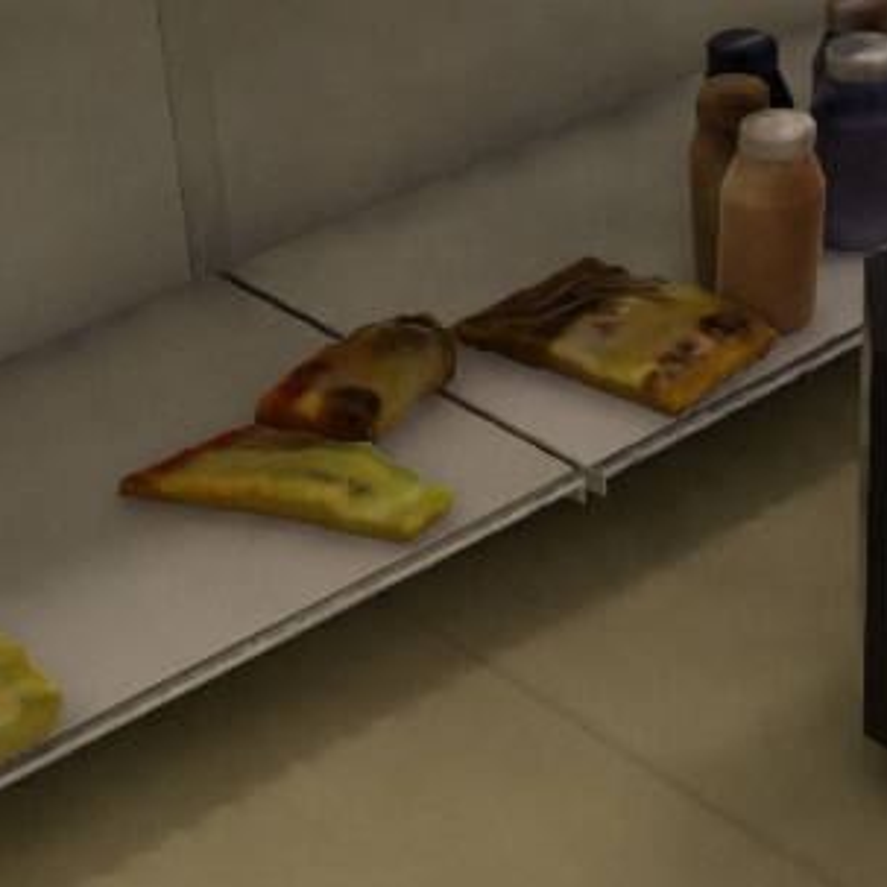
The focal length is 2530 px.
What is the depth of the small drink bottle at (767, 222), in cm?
138.9
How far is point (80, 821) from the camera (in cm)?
124.2
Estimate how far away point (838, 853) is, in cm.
119.1
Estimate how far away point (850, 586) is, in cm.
138.0
